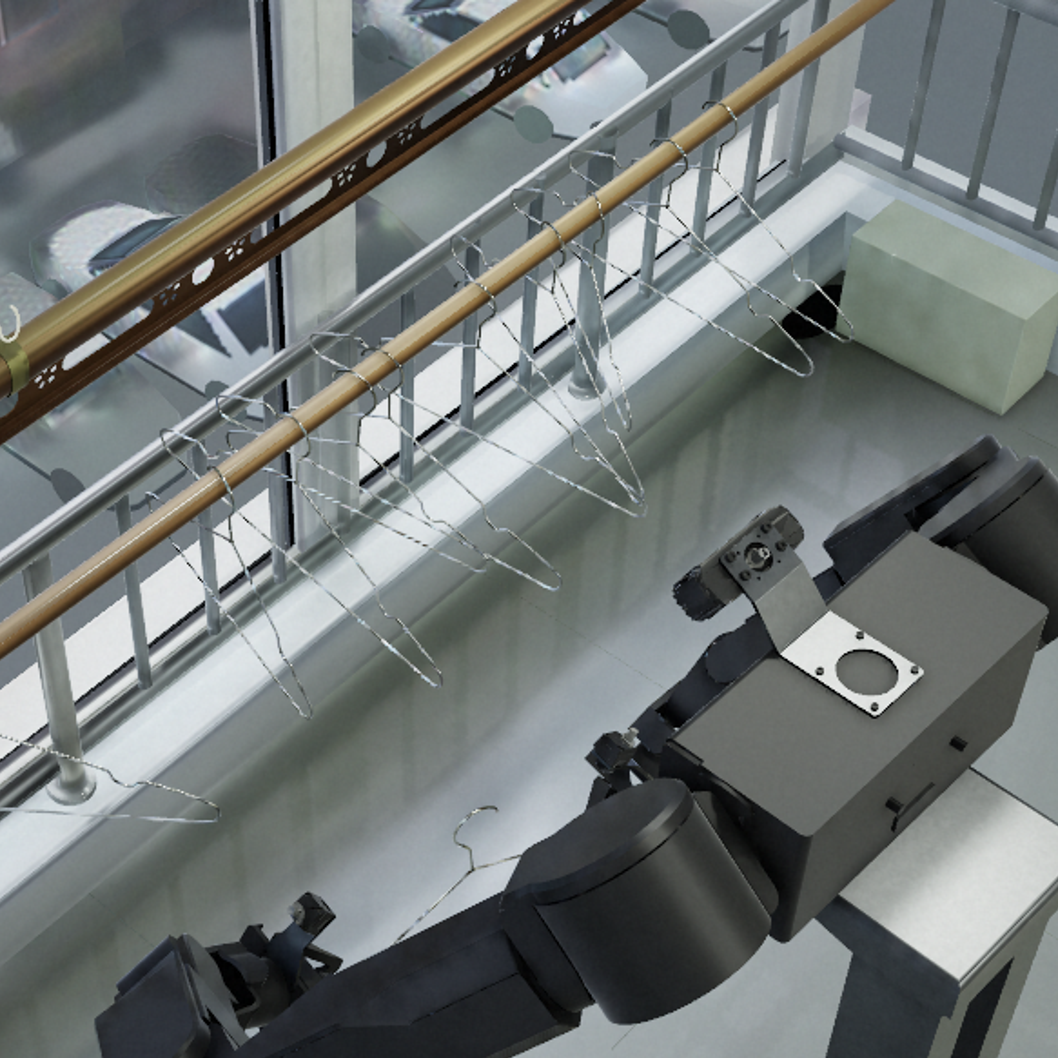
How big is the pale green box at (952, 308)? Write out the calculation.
True size ≈ 34.9 cm
Endpoints: (847, 259), (1048, 353)
Size in pixels = √((1048 − 847)² + (353 − 259)²) = 222 px
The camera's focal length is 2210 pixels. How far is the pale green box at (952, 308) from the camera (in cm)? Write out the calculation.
Distance = focal length × true size / size in pixels = 2210 × 34.9 / 222 = 347.4 cm
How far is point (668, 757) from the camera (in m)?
1.40
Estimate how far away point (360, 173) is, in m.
1.84
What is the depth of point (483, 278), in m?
2.09
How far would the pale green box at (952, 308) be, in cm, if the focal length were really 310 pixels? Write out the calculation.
Distance = focal length × true size / size in pixels = 310 × 34.9 / 222 = 48.7 cm
